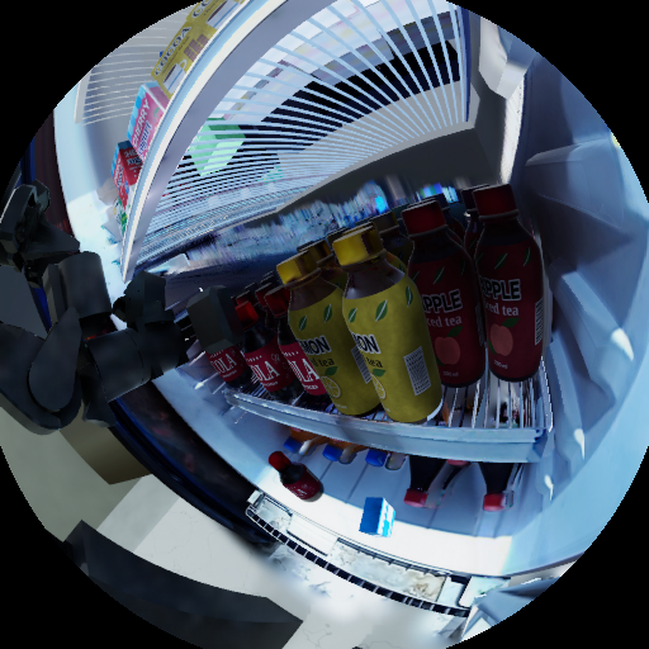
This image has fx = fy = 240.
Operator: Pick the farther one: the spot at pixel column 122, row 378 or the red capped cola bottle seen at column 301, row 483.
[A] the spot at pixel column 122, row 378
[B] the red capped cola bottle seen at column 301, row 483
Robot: B
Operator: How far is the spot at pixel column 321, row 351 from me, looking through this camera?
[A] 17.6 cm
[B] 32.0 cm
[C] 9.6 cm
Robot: A
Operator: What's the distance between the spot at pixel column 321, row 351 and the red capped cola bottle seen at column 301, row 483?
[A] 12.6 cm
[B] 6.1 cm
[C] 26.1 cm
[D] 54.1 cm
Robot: C
